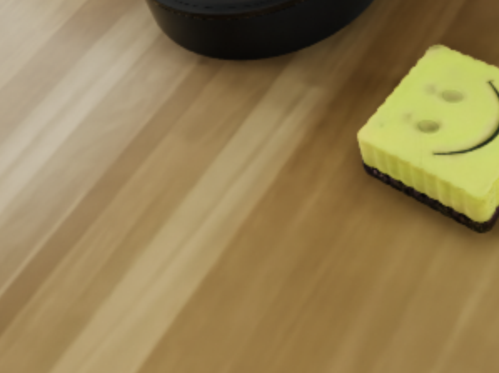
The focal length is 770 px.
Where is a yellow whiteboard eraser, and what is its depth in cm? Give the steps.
Location: (463, 167)
Opposite edges: (420, 203), (494, 66)
Apparent span = sqrt((494 - 420)^2 + (203 - 66)^2) = 156 px
Physical span: about 5.5 cm
Distance = focal length * physical span / apparent span = 770 * 5.5 / 156 = 27.1 cm
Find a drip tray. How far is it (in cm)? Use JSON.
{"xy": [242, 42], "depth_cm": 32.2}
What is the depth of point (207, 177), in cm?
29.7
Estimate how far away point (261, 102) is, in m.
0.316
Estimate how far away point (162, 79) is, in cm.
33.8
